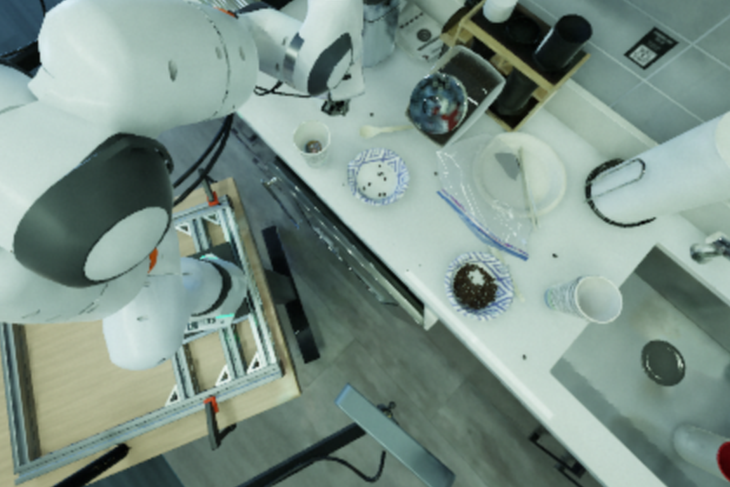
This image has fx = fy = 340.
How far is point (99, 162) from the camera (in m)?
0.228
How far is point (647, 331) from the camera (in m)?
0.926
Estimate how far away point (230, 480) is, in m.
1.453
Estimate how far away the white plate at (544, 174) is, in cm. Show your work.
True span ≈ 20.5 cm
Edges: (521, 132), (552, 208)
Span in pixels = √((552 - 521)² + (208 - 132)²) = 82 px
Depth = focal length · true span / span in pixels = 340 · 20.5 / 82 = 85.0 cm
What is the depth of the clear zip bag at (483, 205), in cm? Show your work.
True span ≈ 26.5 cm
Edges: (469, 137), (492, 246)
Span in pixels = √((492 - 469)² + (246 - 137)²) = 111 px
Depth = focal length · true span / span in pixels = 340 · 26.5 / 111 = 81.2 cm
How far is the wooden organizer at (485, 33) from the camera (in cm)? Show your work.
True span ≈ 25.8 cm
Edges: (467, 14), (550, 97)
Span in pixels = √((550 - 467)² + (97 - 14)²) = 117 px
Depth = focal length · true span / span in pixels = 340 · 25.8 / 117 = 75.0 cm
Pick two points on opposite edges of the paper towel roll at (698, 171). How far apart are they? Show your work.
True span ≈ 13.5 cm
Edges: (688, 130), (707, 205)
Span in pixels = √((707 - 688)² + (205 - 130)²) = 77 px
